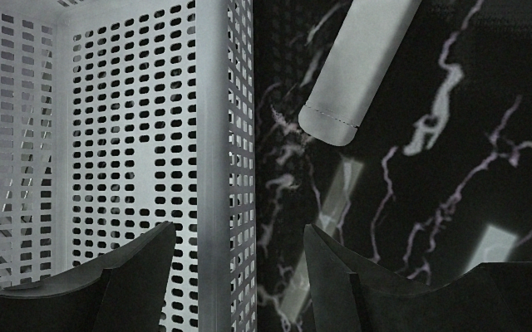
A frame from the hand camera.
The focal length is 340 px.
Question: Is the closest approach of the TCP's axis to the white plastic basket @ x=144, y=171 within 4.6 cm? Answer yes or no.
Answer: No.

Question: Compared with the jaws, is point x=466, y=188 on the left or the right?
Answer: My answer: right.

Question: Given the gripper's current pointing direction, how far ahead of the fingertips is the white plastic basket (centimetres)? No need to be exact.
Answer: Looks like 10 cm.

Question: how far in front of the tool tip is point x=466, y=188, along the approach
In centimetres, please. No need to be exact.
Answer: 3 cm forward.

Question: teleop check: sideways distance from claw to point x=314, y=101 (centimetres)? No need to be exact.
Answer: 4 cm right to line up with point x=314, y=101.

Question: What lateral offset separates point x=16, y=52 from the gripper's fingertips (centimetres)? No need to be exact.
Answer: Approximately 19 cm left.

